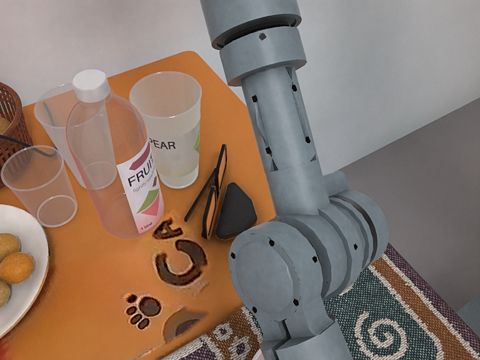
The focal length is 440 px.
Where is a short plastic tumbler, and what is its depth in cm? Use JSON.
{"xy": [29, 181], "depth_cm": 57.1}
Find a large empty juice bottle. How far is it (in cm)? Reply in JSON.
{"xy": [125, 163], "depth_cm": 45.9}
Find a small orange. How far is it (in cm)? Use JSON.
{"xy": [14, 268], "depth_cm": 50.4}
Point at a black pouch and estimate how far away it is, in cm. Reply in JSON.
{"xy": [234, 219], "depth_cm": 57.0}
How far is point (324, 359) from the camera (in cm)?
20.6
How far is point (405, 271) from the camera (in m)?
0.524
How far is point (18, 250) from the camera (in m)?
0.538
